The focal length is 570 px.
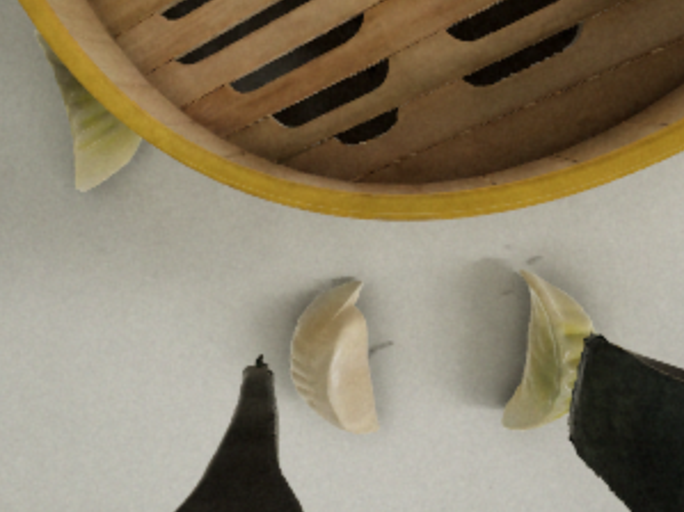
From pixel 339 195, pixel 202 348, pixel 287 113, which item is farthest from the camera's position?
pixel 202 348

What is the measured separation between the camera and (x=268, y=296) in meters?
0.214

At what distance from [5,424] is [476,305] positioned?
21.2 cm

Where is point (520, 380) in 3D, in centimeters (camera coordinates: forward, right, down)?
(21.6, 6.0, 4.5)

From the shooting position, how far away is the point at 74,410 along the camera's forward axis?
233mm

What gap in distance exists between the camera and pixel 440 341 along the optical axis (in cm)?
21.4

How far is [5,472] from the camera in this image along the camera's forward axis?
24.4cm

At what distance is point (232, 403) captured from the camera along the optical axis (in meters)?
0.226

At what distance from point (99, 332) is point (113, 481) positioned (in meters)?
0.073

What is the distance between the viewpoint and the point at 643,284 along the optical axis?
0.674 feet

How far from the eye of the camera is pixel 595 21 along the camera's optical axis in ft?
0.530

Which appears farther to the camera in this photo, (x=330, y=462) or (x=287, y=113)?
(x=330, y=462)

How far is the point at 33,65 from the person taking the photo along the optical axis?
0.645 ft

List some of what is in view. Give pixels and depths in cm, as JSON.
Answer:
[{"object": "green dumpling", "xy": [545, 346], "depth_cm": 19.0}]

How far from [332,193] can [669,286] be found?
0.127 metres

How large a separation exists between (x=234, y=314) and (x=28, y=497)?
0.147 metres

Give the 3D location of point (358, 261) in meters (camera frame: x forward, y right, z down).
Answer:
(0.209, 0.004, 0.002)

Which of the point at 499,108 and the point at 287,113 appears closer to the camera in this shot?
the point at 499,108
